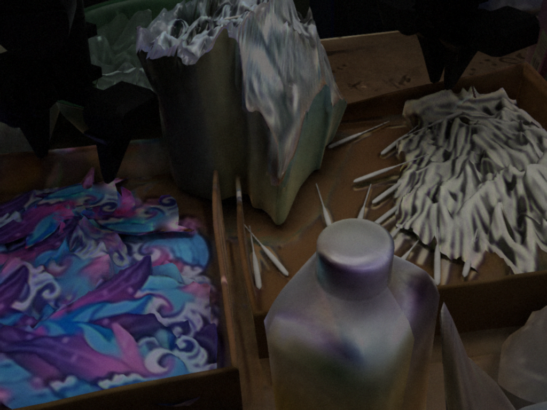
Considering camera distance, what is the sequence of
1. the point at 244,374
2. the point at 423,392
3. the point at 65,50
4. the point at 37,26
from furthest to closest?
the point at 65,50, the point at 244,374, the point at 37,26, the point at 423,392

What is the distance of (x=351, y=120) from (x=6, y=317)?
1.496 ft

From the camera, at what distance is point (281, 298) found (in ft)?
1.226

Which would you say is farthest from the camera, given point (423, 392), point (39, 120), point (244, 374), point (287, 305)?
point (39, 120)

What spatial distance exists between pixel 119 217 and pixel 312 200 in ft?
0.649

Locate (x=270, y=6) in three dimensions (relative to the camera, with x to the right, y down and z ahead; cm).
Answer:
(-0.3, -18.0, 63.5)

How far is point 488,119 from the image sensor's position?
78.0 cm

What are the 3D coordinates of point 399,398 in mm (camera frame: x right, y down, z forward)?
(71, 108, 392)

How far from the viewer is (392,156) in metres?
0.786

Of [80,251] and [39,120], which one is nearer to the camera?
[80,251]

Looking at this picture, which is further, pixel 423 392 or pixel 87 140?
pixel 87 140

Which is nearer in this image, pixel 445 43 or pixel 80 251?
pixel 80 251

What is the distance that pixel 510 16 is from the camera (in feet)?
2.183

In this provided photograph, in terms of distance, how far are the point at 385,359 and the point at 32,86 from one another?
37.6cm

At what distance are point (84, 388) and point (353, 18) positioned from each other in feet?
2.545

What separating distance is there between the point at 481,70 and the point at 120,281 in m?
0.583

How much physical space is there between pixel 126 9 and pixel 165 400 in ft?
1.982

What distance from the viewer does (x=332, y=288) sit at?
355 millimetres

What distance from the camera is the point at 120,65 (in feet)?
2.723

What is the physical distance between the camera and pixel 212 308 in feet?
2.017

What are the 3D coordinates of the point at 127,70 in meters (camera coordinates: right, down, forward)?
(-0.167, -0.154, 0.805)

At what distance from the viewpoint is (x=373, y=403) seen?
1.171ft

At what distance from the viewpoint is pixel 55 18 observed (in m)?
0.522
